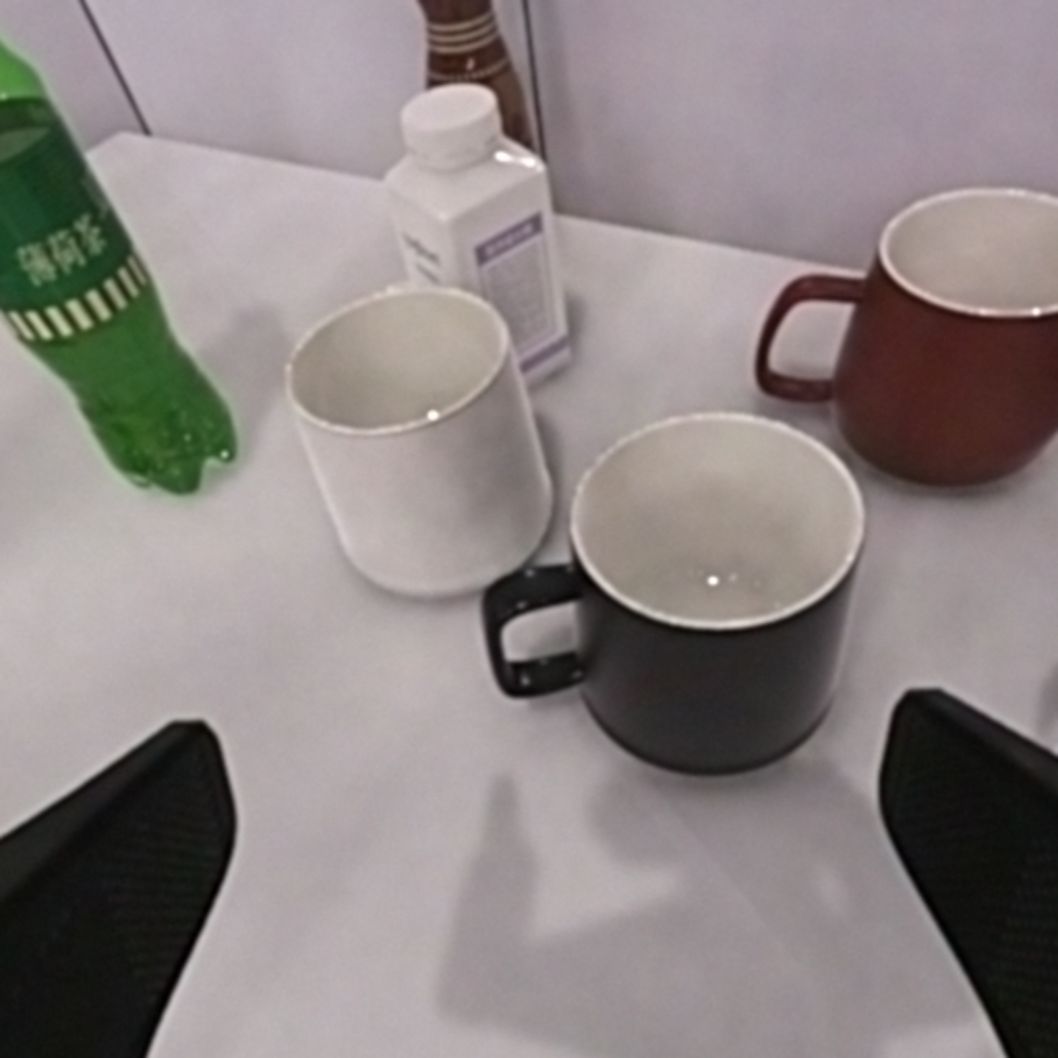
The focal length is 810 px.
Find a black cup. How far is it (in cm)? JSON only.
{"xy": [676, 560], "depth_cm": 31.5}
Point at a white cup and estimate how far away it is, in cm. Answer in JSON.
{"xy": [367, 421], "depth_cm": 35.2}
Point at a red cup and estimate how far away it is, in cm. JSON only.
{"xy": [990, 268], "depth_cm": 33.3}
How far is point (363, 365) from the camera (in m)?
0.333
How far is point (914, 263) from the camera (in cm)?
33.4
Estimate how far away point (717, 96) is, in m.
0.403
